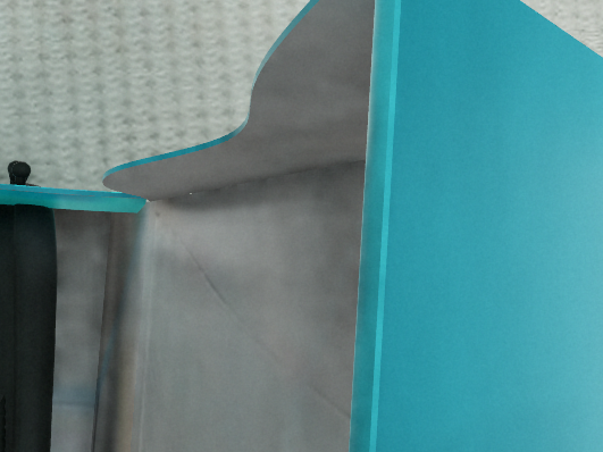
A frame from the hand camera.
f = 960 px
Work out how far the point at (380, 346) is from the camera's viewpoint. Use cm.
The depth is 11.7 centimetres.
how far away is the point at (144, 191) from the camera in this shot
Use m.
Looks like 0.327 metres.
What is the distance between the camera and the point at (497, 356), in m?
It's roughly 0.142 metres from the lens.
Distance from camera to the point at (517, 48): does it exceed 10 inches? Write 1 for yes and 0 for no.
0
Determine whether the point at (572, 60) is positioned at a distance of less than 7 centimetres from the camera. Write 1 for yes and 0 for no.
0
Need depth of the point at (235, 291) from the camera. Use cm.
Maybe 30.7 centimetres.
